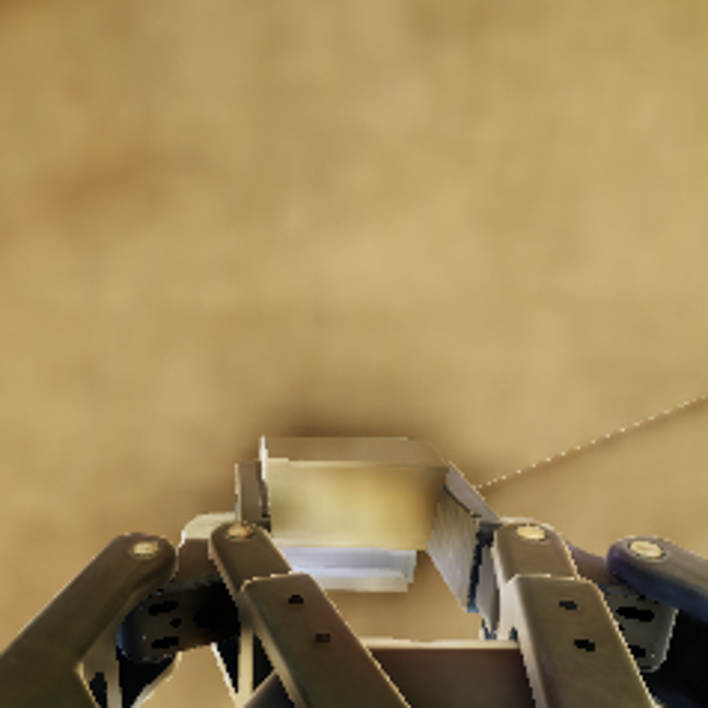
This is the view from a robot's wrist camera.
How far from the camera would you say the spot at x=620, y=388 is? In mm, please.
194 mm

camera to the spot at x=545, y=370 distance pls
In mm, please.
190 mm

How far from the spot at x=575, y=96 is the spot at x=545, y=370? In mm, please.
71 mm

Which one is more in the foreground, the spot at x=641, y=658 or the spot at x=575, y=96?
The spot at x=641, y=658

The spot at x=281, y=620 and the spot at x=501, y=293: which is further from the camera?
The spot at x=501, y=293

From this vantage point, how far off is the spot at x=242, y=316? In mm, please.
173 mm

